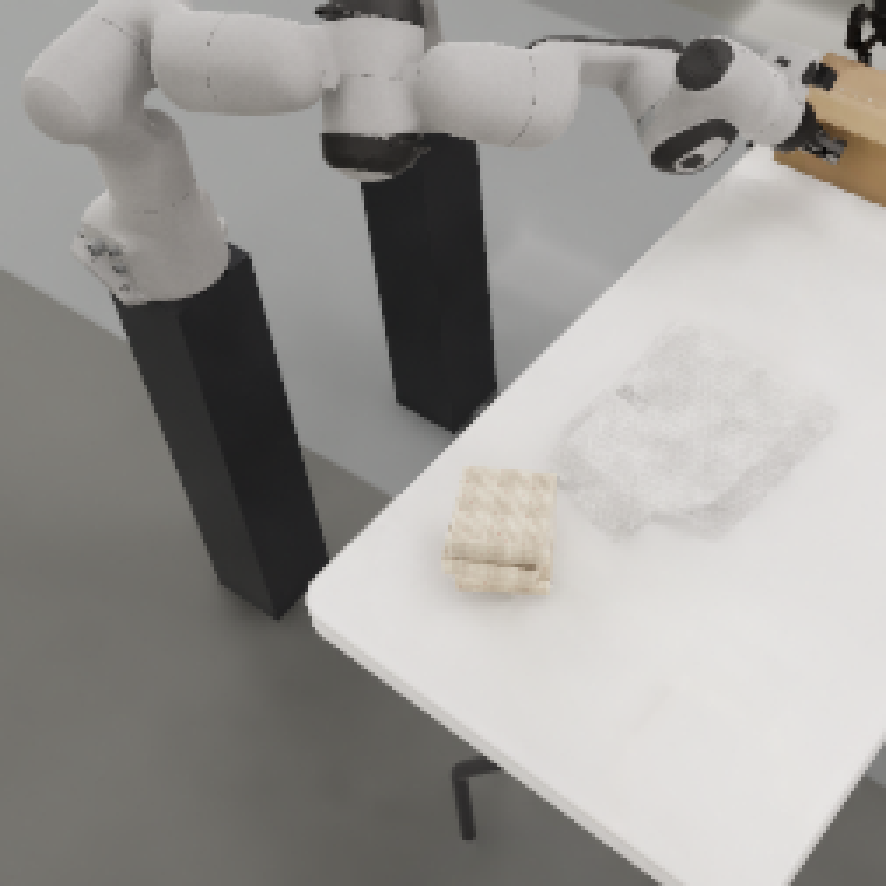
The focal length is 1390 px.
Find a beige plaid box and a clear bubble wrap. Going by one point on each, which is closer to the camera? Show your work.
Beige plaid box: pixel (499, 530), depth ~ 146.1 cm
Clear bubble wrap: pixel (632, 453), depth ~ 162.9 cm
Depths: 146.1 < 162.9
Answer: beige plaid box
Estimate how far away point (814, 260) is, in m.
1.837
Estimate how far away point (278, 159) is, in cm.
320.7
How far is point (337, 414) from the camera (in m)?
2.700
